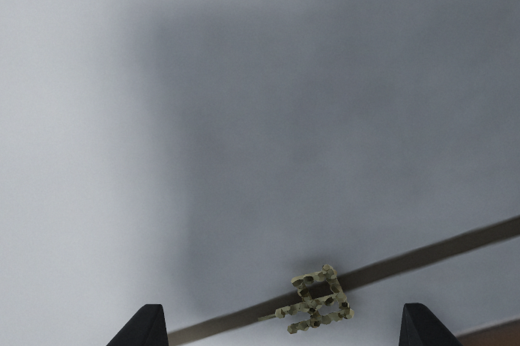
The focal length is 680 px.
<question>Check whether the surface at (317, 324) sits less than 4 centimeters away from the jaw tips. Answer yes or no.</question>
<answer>Yes.</answer>
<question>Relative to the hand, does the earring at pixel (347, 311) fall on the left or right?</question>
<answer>right</answer>
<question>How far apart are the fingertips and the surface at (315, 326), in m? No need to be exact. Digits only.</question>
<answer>0.02</answer>
